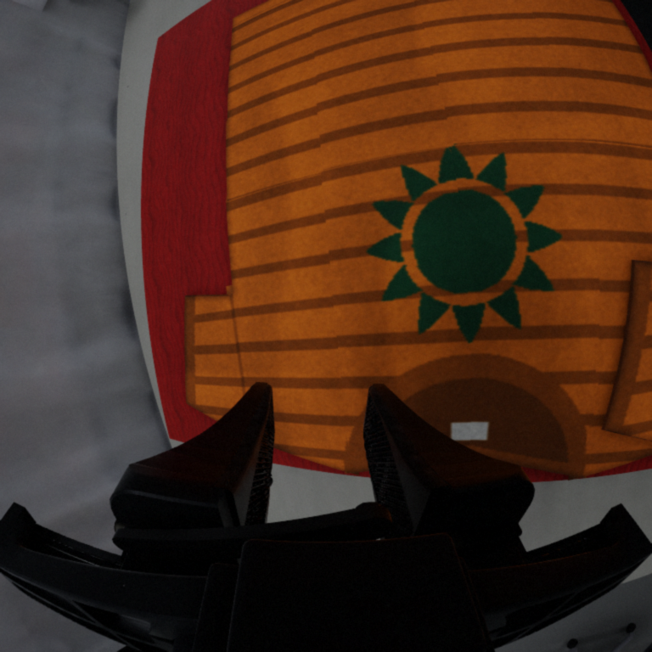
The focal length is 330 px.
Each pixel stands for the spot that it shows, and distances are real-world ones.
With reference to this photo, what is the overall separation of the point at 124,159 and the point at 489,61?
0.55 m

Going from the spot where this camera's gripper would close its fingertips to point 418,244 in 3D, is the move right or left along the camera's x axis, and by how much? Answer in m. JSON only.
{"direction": "right", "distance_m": 0.054}

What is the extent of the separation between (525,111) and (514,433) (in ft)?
0.62

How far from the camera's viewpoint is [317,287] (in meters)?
0.20

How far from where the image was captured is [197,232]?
0.805 ft

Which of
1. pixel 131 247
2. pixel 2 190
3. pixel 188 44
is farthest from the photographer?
pixel 131 247

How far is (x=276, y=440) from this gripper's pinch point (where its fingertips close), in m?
0.13

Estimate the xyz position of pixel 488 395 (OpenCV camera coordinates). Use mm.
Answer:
(93, 39, 167)

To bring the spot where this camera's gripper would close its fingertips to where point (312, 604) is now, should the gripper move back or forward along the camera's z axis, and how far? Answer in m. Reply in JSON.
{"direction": "back", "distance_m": 0.101}

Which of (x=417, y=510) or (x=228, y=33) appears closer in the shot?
(x=417, y=510)

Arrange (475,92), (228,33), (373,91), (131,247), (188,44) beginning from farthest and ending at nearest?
(131,247) → (188,44) → (228,33) → (373,91) → (475,92)

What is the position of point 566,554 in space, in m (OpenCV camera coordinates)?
(0.060, 0.057, 0.051)

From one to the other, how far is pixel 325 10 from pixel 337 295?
0.755 ft

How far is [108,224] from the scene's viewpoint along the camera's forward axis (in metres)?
0.43

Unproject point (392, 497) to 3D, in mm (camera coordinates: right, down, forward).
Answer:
(18, 46, 78)

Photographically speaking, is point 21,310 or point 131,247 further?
point 131,247

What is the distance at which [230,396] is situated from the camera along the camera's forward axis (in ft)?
0.80

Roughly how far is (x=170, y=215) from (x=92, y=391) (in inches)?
11.13

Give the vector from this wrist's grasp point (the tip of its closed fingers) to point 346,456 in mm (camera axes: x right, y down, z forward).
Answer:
(16, 59, 88)

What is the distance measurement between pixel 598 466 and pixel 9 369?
1.861ft

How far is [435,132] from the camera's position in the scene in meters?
0.16

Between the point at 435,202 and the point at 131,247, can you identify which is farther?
the point at 131,247

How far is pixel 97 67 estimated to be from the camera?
15.34 inches

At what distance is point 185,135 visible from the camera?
0.24m

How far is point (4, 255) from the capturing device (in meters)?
0.27

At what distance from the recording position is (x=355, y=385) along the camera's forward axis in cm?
20.0

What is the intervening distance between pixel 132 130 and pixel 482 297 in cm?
58.8
